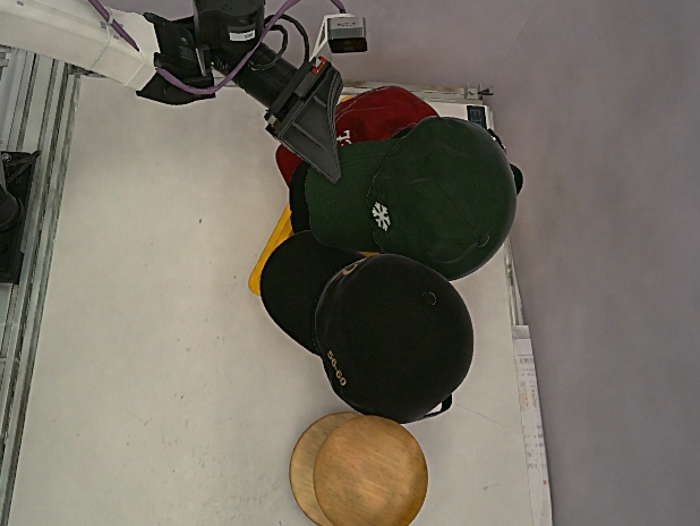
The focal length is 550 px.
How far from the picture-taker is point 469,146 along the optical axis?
584mm

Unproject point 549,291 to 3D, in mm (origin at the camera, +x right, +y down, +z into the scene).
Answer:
(296, 43, 811)

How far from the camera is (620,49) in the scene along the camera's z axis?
0.645m

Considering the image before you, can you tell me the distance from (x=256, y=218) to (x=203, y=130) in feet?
0.587

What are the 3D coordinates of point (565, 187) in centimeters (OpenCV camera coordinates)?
(29.9, -10.5, 76.1)

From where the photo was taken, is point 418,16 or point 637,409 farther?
point 418,16

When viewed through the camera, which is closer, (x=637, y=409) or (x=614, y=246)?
(x=637, y=409)

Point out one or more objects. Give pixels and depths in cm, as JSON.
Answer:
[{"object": "black hat", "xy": [372, 328], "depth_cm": 55.2}, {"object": "dark green hat", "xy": [453, 211], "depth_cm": 55.6}, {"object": "wooden hat stand", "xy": [344, 481], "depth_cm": 55.2}]

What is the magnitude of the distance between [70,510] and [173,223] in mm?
415

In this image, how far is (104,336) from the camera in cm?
78.3

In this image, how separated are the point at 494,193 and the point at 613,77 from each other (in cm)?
24.0

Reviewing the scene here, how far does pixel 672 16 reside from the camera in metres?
0.560

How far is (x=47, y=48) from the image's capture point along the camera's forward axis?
516mm

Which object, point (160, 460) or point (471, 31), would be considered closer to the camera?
point (160, 460)

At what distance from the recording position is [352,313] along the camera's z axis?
1.860ft

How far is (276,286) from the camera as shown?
66.4cm

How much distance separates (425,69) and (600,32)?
0.381m

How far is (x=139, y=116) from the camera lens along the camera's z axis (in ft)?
2.963
